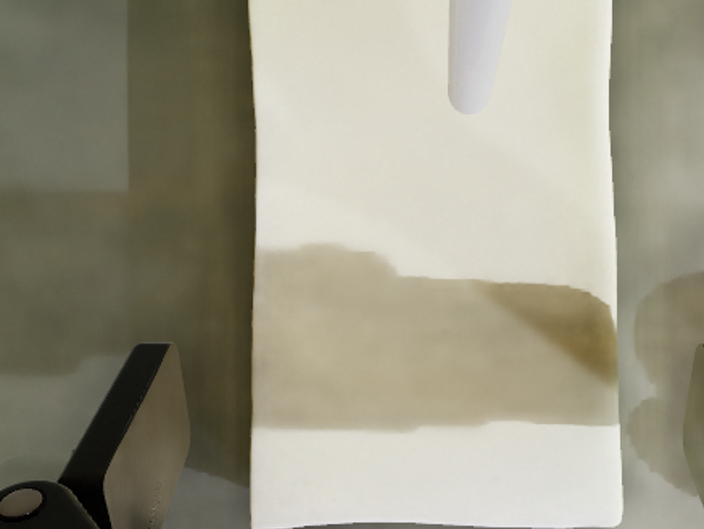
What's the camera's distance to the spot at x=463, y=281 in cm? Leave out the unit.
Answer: 16.0
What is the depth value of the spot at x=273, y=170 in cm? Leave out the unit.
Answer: 16.3
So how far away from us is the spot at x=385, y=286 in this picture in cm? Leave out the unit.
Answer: 16.1
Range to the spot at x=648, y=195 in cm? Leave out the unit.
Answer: 17.8
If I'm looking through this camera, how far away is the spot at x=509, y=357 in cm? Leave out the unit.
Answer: 15.8
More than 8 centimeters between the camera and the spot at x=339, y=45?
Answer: yes
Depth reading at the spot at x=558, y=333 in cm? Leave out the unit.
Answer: 15.7
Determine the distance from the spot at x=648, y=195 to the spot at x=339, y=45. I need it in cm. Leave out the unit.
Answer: 7.0
